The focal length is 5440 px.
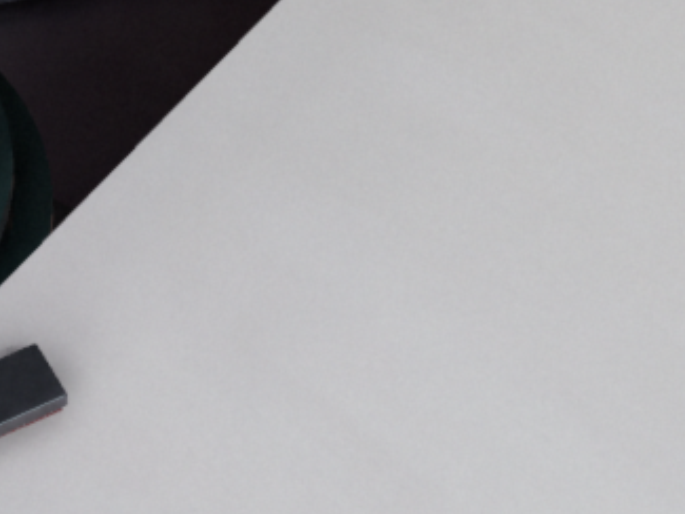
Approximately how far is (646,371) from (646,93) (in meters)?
0.08

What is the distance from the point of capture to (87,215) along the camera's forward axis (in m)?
1.42

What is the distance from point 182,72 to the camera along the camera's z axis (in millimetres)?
2580

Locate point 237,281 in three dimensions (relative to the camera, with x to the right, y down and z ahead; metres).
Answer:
(-0.027, 0.006, 1.416)

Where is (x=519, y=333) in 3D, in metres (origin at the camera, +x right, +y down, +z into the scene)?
(0.046, 0.020, 1.413)

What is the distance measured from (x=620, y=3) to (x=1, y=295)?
0.19 m

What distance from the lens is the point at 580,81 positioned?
145.2cm

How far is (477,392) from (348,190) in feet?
0.22

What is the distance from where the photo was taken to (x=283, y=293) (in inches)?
55.71

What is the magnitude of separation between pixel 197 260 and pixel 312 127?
51 millimetres

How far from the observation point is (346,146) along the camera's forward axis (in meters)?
1.44

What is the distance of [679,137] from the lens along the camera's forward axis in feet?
4.74

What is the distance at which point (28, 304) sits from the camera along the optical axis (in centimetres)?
141.0

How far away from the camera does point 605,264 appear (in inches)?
56.07

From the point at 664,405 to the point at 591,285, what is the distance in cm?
3.9

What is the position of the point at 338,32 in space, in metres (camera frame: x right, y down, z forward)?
(-0.001, -0.060, 1.455)

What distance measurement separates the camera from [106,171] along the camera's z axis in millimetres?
2551
